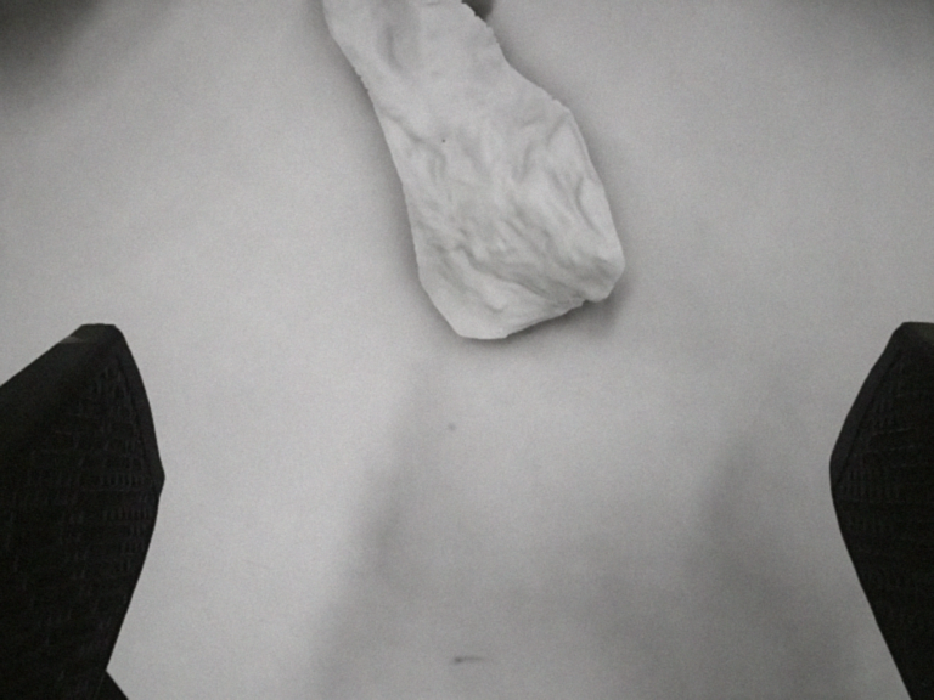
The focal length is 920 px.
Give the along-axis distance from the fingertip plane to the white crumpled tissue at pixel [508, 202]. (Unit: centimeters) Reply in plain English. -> Along the gripper's pointing direction, the white crumpled tissue at pixel [508, 202] lies ahead of the fingertips by 9.2 cm.
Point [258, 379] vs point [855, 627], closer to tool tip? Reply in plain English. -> Of point [258, 379] and point [855, 627], the manipulator's fingertips sit nearer to point [258, 379].
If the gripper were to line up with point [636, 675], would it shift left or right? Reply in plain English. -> The side of the gripper that point [636, 675] is on is the right.
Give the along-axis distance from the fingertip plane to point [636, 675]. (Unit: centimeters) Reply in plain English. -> To be level with point [636, 675], the gripper must still advance 6.3 cm.
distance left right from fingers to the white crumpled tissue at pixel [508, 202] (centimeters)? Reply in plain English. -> To line the gripper up with the white crumpled tissue at pixel [508, 202], it needs to move 0.5 cm right.
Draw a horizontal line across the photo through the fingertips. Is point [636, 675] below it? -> Yes.
